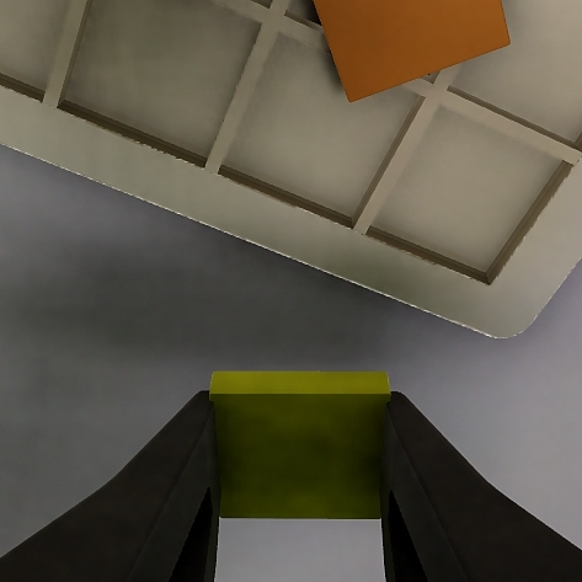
- Which would the camera see as farther away: the spot at (259, 368) or the spot at (65, 46)?
- the spot at (259, 368)
- how far away is the spot at (281, 1) from the camera in this shot
Answer in cm.
- about 11.5cm
- At what distance from the camera does the spot at (574, 431) appear in cm?
- about 16.9cm
- What distance is the spot at (404, 309) from the camera at in cm?
- about 15.3cm
- From where this photo was taken, how far away is the spot at (4, 54) in cm?
- about 12.5cm
- If I'm looking through this camera, how far away is the spot at (229, 73) in cm?
- about 12.6cm
- What distance separates the spot at (259, 368) from the spot at (4, 54) in cm?
- about 7.9cm
- The spot at (65, 46) to the spot at (404, 309), how far in cm?
- about 8.1cm
